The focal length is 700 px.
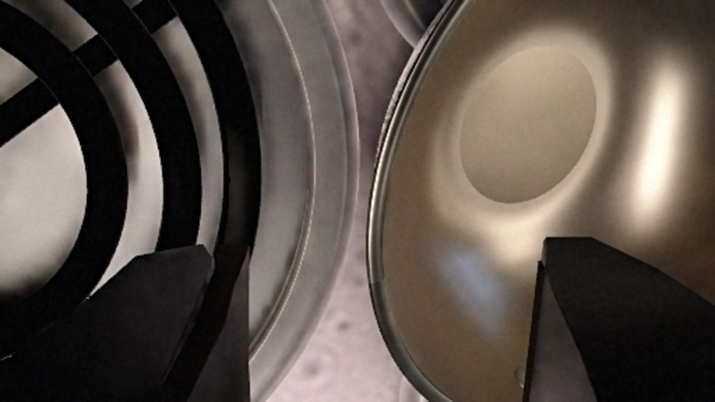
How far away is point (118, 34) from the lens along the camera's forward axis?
0.103m

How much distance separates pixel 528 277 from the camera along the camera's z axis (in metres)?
0.145

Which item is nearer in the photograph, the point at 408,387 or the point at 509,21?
the point at 509,21

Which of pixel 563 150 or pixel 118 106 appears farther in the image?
pixel 563 150

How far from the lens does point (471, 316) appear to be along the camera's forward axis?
135mm

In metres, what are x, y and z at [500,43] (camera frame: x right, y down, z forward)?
(0.026, -0.028, 0.125)

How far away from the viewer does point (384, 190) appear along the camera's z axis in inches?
3.58

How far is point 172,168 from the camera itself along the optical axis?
109 mm

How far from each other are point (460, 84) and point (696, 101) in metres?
0.052

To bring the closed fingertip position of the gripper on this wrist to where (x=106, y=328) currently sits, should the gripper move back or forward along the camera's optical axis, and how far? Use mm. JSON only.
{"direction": "back", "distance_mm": 25}

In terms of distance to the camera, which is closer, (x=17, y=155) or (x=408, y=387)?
(x=17, y=155)

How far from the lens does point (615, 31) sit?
0.133m

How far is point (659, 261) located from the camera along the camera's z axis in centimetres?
14.7

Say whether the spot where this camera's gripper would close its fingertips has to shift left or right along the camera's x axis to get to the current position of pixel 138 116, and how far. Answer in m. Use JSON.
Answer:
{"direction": "left", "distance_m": 0.041}

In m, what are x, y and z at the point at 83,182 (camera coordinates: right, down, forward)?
(-0.047, -0.003, 0.118)

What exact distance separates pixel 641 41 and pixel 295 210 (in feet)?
0.245

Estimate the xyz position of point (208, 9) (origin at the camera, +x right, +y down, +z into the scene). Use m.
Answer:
(-0.023, -0.029, 0.106)

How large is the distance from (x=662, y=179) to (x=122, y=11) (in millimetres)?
111

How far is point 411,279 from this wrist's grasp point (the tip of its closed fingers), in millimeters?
44

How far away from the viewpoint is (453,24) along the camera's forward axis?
85mm

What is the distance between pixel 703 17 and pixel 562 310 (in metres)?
0.094

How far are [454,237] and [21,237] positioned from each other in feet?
0.256

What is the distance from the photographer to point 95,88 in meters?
0.106

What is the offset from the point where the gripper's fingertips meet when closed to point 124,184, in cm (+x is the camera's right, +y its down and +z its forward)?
(-4.0, -1.5, 2.9)
